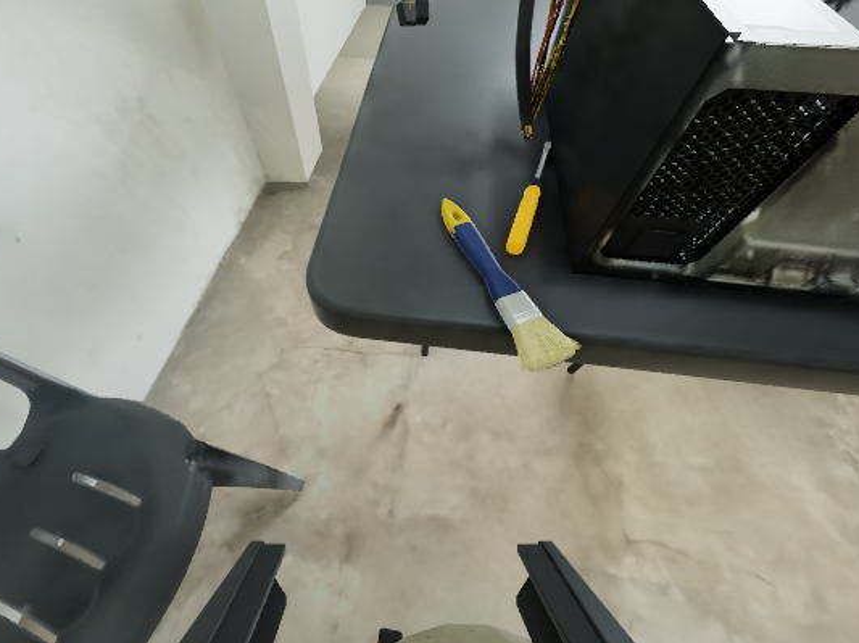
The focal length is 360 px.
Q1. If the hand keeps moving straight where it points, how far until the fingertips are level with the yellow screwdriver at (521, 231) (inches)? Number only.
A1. 7.7

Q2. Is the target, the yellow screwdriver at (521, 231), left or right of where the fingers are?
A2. right

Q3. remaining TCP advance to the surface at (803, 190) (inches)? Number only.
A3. 3.9

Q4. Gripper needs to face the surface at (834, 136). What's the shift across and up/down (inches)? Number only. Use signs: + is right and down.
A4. [+9.5, -7.2]

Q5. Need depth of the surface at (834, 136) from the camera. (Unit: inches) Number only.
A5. 7.9

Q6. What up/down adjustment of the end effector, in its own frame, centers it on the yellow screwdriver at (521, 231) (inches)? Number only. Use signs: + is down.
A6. -6.1

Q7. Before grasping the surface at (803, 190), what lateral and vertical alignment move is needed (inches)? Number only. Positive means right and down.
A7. [+10.1, -6.4]

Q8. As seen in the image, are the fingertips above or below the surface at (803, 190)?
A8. below

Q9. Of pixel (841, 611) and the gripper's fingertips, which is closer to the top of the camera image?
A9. the gripper's fingertips

